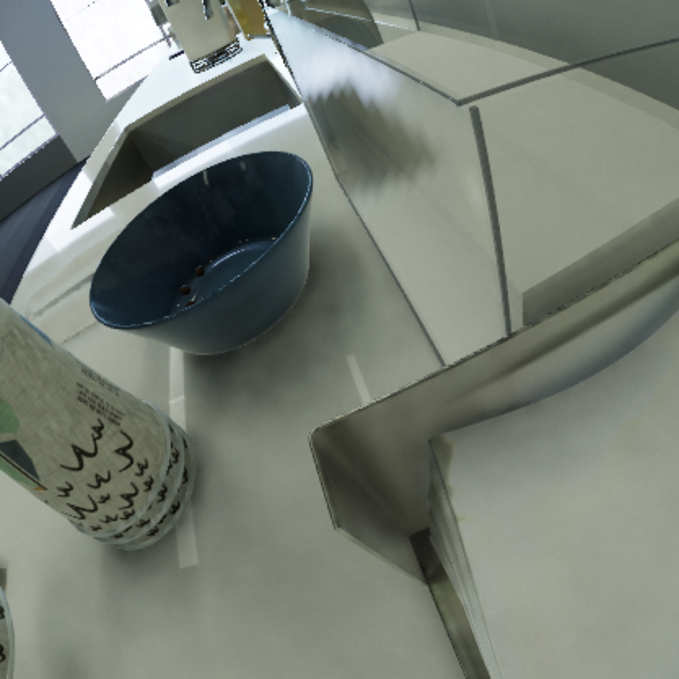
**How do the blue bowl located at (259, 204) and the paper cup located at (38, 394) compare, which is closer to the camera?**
the paper cup

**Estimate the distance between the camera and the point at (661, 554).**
around 74 mm

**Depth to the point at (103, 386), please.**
around 194 mm

